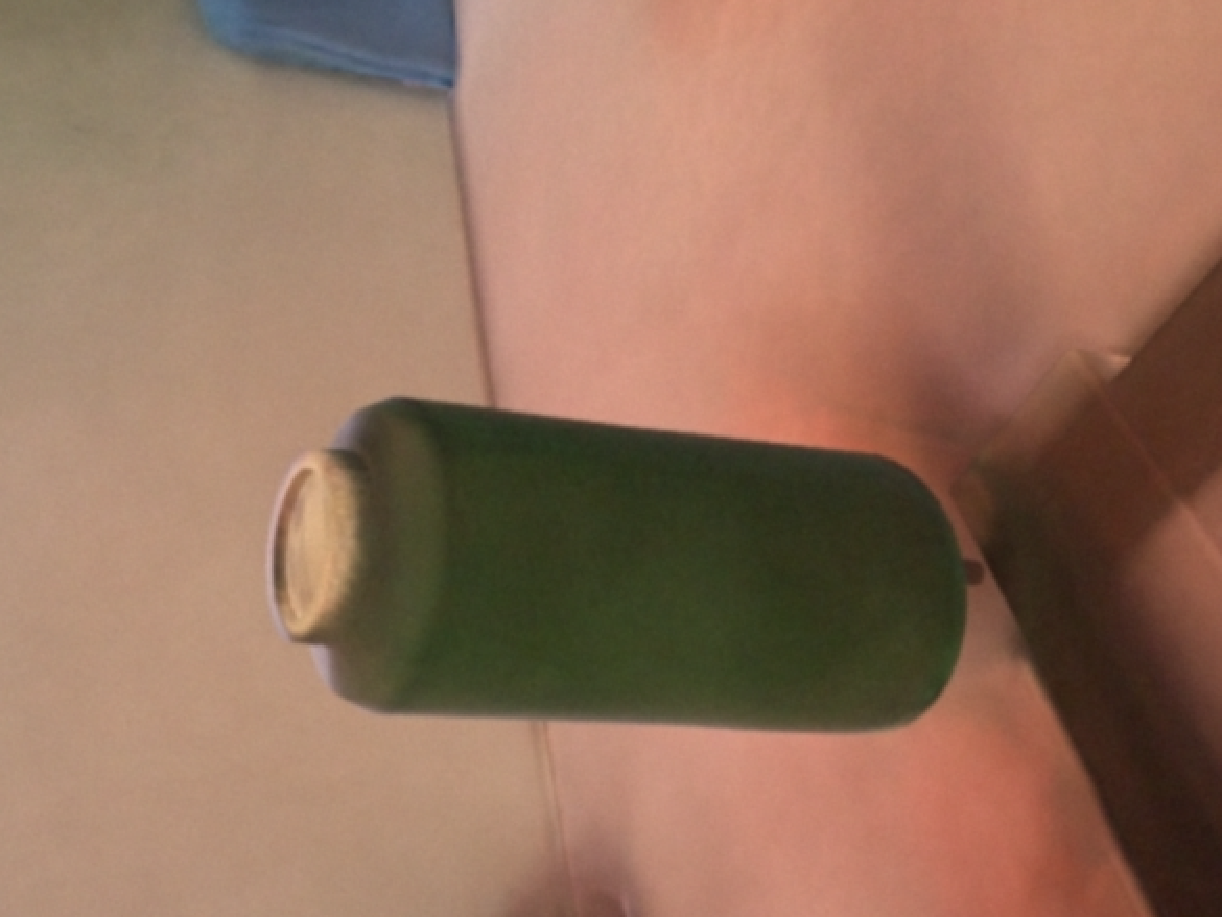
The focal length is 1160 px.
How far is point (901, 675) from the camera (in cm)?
17.8
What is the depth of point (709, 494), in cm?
16.6
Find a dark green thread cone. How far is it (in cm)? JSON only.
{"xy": [473, 581], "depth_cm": 14.2}
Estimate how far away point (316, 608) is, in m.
0.14
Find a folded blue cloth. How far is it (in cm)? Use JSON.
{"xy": [360, 9], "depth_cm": 79.0}
